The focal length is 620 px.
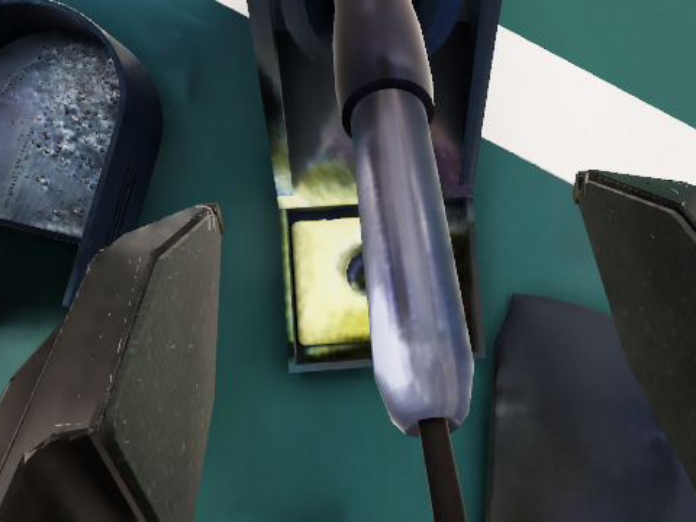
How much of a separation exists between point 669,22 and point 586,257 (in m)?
0.110

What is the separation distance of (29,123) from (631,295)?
9.72 inches

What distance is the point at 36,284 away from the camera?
9.98 inches

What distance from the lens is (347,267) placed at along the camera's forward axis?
24.8 cm

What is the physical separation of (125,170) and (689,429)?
21.1 cm

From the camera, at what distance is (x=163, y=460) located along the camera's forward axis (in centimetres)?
6.8

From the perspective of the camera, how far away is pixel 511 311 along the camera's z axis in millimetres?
249

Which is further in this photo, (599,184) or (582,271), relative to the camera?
(582,271)

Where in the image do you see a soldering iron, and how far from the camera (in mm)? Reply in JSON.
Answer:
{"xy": [383, 110], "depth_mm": 122}

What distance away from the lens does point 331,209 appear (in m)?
0.251

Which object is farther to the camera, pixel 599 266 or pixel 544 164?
pixel 544 164

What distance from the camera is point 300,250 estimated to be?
24.4cm

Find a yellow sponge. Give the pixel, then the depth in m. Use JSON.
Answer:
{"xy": [325, 293], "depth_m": 0.243}

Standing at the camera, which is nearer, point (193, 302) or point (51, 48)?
point (193, 302)

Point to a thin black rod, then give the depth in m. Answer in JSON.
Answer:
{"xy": [450, 496], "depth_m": 0.081}

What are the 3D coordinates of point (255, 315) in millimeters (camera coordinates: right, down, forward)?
(-37, 22, 252)

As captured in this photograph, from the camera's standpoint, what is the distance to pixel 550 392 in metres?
0.239

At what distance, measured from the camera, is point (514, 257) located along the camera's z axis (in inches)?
10.00

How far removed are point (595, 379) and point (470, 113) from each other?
114 mm

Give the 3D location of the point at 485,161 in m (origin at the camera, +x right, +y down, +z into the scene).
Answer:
(0.057, -0.042, 0.257)
